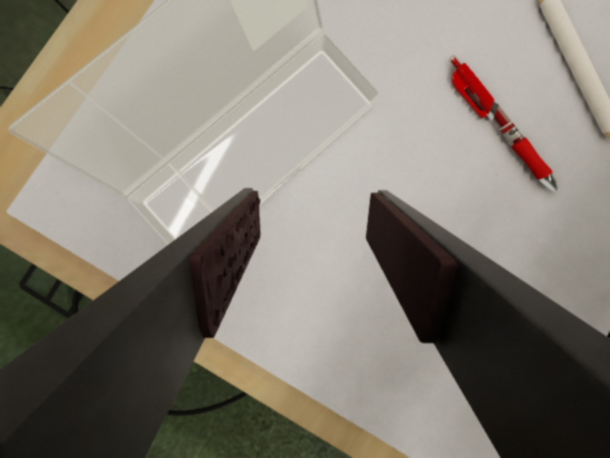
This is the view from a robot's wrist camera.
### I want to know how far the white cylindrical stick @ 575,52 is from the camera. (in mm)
Around 222 millimetres.

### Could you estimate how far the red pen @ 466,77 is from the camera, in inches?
Around 8.6 inches.

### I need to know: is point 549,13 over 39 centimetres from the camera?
No.

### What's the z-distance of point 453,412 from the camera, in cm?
Around 21.3 centimetres.

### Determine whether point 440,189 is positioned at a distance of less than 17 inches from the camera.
Yes.

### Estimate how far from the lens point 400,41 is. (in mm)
Around 227 millimetres.

